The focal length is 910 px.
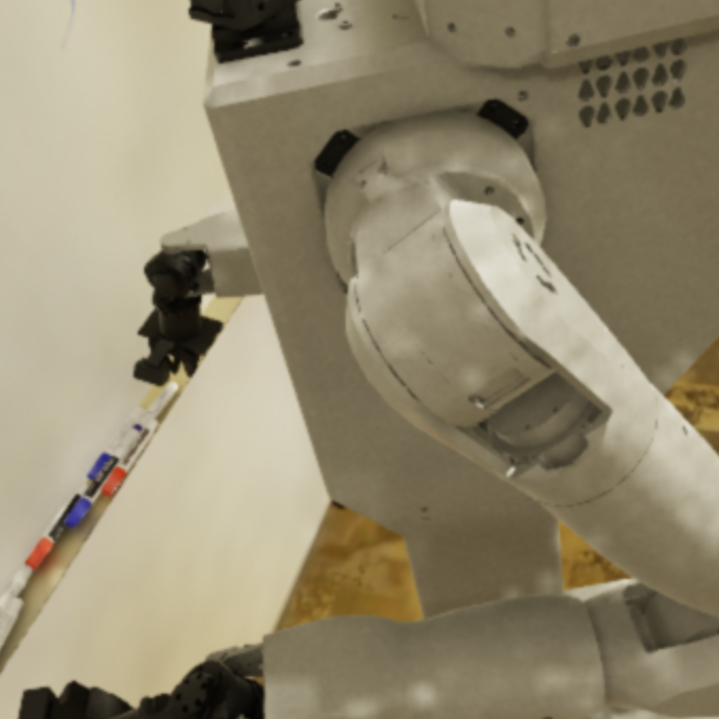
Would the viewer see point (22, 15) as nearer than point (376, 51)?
No

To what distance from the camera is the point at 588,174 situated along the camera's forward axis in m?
0.652

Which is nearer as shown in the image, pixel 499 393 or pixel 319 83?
pixel 499 393

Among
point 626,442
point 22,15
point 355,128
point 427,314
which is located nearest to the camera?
point 427,314

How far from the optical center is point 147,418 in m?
1.376

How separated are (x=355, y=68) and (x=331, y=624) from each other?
460mm

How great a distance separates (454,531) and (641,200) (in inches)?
15.40

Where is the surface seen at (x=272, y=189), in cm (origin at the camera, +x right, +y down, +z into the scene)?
(-6.1, -12.0, 63.8)

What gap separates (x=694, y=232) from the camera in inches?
27.30

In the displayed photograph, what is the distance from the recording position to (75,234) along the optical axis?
1.242 m

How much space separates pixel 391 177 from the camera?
58.7cm

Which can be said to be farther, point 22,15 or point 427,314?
point 22,15

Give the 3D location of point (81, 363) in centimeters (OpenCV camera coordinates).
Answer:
(-38.9, 0.5, 128.5)

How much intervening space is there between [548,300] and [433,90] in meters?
0.176

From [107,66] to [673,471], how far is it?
0.993 metres

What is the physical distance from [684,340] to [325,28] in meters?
0.391

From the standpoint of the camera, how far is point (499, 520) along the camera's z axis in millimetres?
906

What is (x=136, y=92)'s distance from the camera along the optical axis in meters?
1.335

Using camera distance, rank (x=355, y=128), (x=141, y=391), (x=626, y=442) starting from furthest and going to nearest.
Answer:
(x=141, y=391) > (x=355, y=128) > (x=626, y=442)

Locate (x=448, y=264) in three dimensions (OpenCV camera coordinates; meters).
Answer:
(0.050, -0.054, 0.510)

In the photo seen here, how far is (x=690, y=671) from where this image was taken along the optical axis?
73.8cm

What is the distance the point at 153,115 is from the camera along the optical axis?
1.380 m

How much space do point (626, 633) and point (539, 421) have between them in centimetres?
27.6
